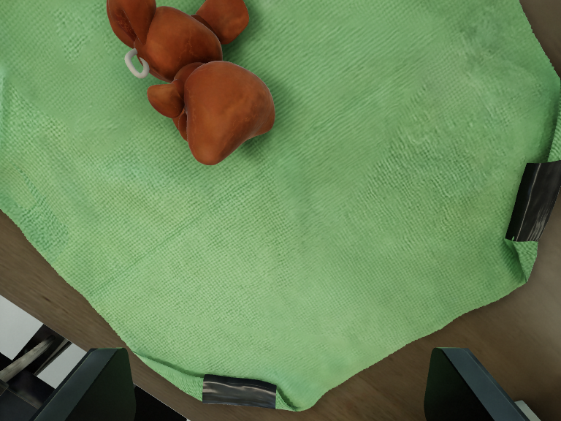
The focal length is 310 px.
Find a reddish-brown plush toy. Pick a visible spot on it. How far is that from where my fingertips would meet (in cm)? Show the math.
Where the fingertips would meet: pixel (281, 356), depth ≈ 8.4 cm
Reddish-brown plush toy: pixel (215, 86), depth ≈ 12.5 cm
Forward = object depth − fingertip depth = 12.5 − 8.4 = 4.1 cm
Right of the fingertips ≈ -2.7 cm
Down from the fingertips ≈ -9.0 cm
Straight-line distance = √(forward² + right² + down²) = √(4.1² + (-2.7)² + (-9.0)²) = 10.3 cm
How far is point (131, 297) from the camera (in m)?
0.195
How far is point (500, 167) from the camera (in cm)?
17.4
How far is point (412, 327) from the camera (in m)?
0.199
